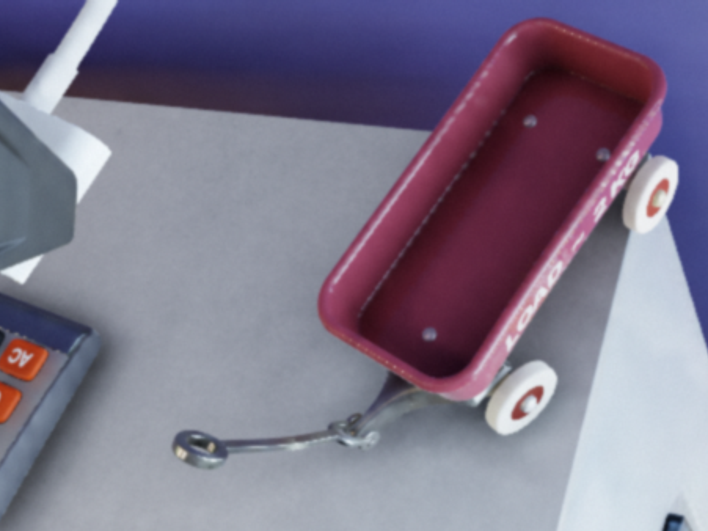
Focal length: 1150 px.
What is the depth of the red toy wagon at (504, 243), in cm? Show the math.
Actual span ≈ 12.3 cm
Edges: (341, 444), (654, 60)
Apparent span = √((654 − 341)² + (444 − 60)²) = 495 px
Distance = focal length × actual span / apparent span = 1150 × 12.3 / 495 = 28.6 cm
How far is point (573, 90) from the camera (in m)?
0.306
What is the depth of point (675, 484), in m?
0.431
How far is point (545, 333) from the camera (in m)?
0.308
